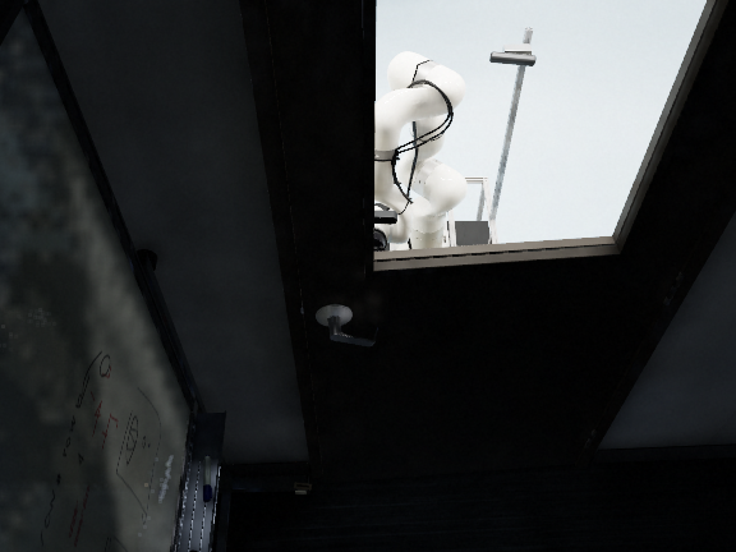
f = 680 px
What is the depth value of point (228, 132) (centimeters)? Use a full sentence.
The distance from the camera to point (228, 132) is 127 cm.
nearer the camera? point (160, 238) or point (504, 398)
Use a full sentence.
Measured from the camera, the closer of point (160, 238) and point (504, 398) is point (160, 238).
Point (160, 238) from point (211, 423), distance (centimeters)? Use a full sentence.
The segment joining point (160, 238) and point (211, 423) has a length of 61 cm.
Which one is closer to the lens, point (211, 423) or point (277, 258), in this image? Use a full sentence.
For point (211, 423) versus point (277, 258), closer to the camera is point (277, 258).
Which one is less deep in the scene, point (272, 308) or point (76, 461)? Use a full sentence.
In the comparison between point (272, 308) and point (76, 461), the closer to the camera is point (76, 461).
